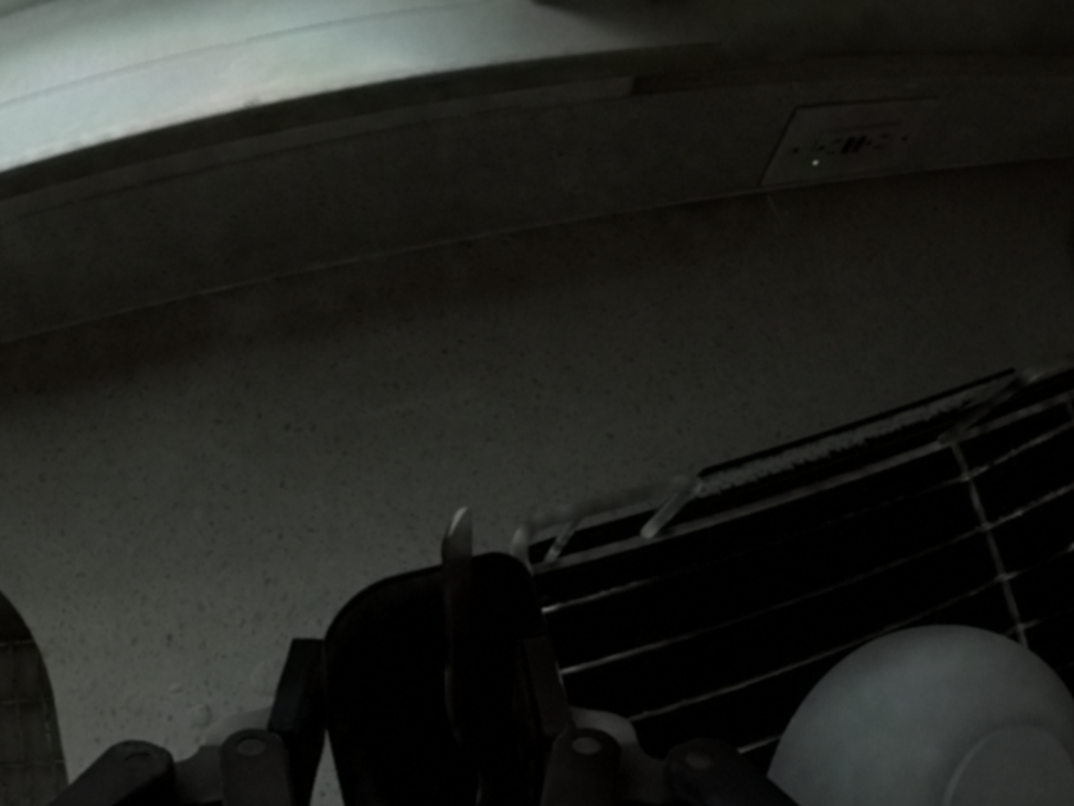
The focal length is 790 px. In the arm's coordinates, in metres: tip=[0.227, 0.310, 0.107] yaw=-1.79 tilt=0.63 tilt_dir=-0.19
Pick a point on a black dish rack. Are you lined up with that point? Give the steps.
Black dish rack: at (1016, 476)
Where the gripper would land if lowered straight down: (430, 684)
Error right in the image ≈ 0.324 m
Error up in the image ≈ 0.085 m
Image right, in the arm's axes = (cos(yaw), sin(yaw)) = (cos(-1.79), sin(-1.79)) = (-0.217, -0.976)
Image up, in the arm's axes = (-sin(yaw), cos(yaw)) = (0.976, -0.217)
Move = error right × image right + error up × image up = 0.324 × (-0.217, -0.976) + 0.085 × (0.976, -0.217) = (0.013, -0.335) m
Target = tip + move = (0.227, 0.310) + (0.013, -0.335) = (0.240, -0.025) m
Distance to move = √(0.013² + (-0.335)²) = 0.335 m
Lined up (within 0.02 m)? 0.335 ≥ 0.02, so no
